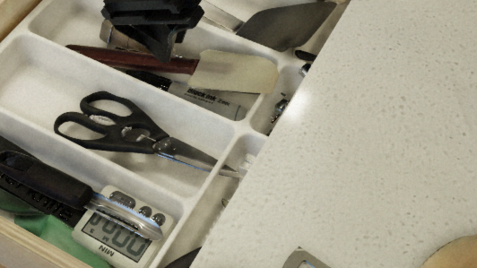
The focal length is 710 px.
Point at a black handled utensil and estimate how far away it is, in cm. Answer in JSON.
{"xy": [27, 167], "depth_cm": 68.0}
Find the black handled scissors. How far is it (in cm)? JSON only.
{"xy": [113, 135], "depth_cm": 68.9}
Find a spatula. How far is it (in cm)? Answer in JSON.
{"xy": [256, 75], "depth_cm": 71.4}
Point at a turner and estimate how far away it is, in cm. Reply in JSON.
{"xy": [281, 27], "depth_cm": 76.0}
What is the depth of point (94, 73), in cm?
74.4
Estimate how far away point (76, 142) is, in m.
0.684
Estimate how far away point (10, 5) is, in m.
0.752
